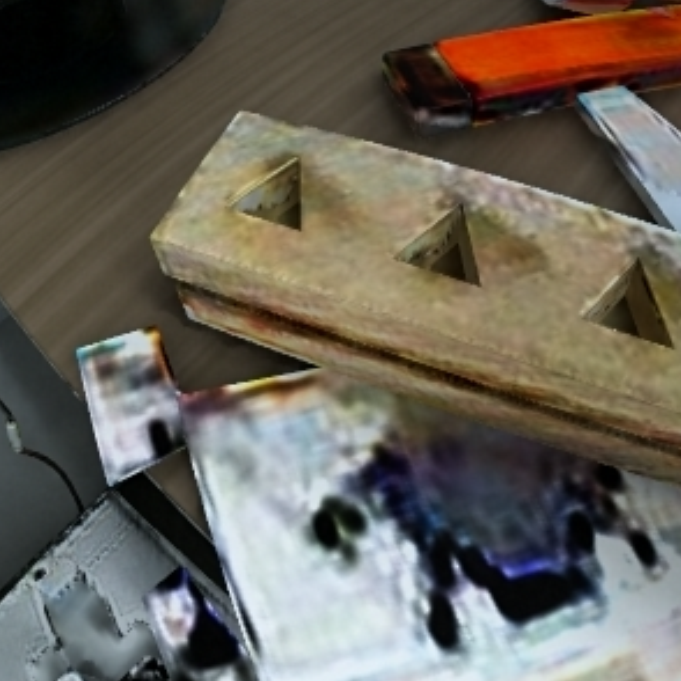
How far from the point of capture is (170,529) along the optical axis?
0.939 m

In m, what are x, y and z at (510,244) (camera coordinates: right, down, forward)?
(0.042, -0.024, 0.171)

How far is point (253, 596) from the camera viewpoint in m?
0.167

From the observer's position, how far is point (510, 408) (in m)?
0.175

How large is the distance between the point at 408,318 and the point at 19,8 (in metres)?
0.243

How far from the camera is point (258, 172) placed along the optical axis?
0.193 metres

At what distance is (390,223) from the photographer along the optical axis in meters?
0.178

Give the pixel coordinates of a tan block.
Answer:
(362,251)

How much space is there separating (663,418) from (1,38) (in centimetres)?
30.9

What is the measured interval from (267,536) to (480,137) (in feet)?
0.556

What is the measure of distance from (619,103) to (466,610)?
0.205 meters

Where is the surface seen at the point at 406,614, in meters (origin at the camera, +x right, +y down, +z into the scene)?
(0.014, 0.065, 0.161)

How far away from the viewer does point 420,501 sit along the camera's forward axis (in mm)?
177

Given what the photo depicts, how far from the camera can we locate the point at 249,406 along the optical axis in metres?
0.197

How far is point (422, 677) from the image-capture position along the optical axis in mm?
152
